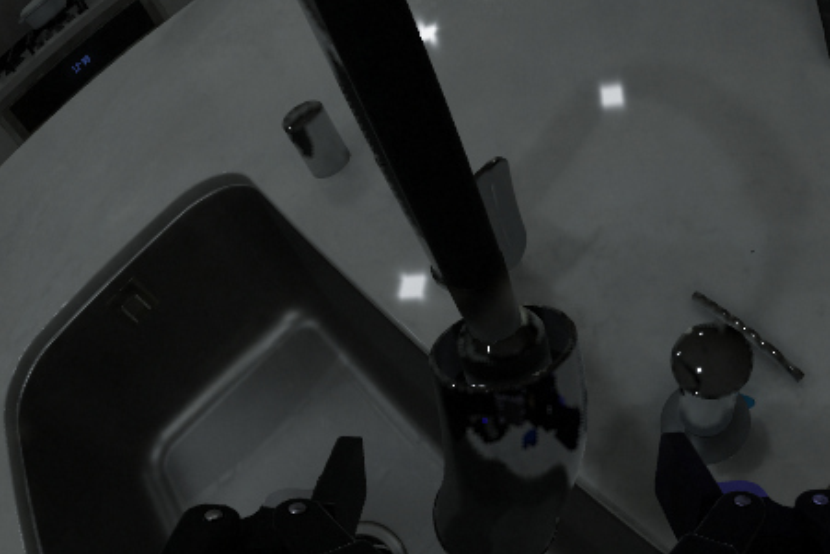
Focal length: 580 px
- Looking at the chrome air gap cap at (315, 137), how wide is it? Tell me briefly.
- 42 mm wide.
